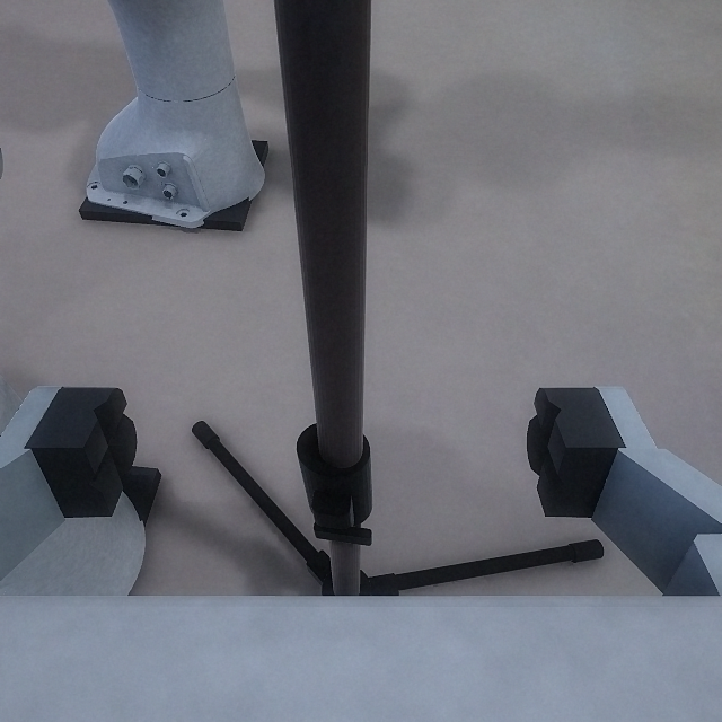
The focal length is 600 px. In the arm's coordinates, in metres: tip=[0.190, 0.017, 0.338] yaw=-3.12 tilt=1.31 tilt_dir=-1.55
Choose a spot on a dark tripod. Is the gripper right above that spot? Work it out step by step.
Dark tripod: pixel (315, 134)
Spot straight below the gripper: (349, 703)
Error right in the picture: about -0.004 m
Error up in the picture: about 0.059 m
Picture right, in the arm's axes = (cos(yaw), sin(yaw)) = (cos(-3.12), sin(-3.12)) = (-1.000, -0.022)
Picture up, in the arm's axes = (-sin(yaw), cos(yaw)) = (0.022, -1.000)
Move = error right * picture right + error up * picture up = -0.004 * (-1.000, -0.022) + 0.059 * (0.022, -1.000) = (0.005, -0.059) m
Goal = tip + move = (0.190, 0.017) + (0.005, -0.059) = (0.195, -0.042) m
Distance to move = sqrt(0.005^2 + (-0.059)^2) = 0.059 m
Lined up (within 0.02 m)? 0.059 >= 0.02, so no
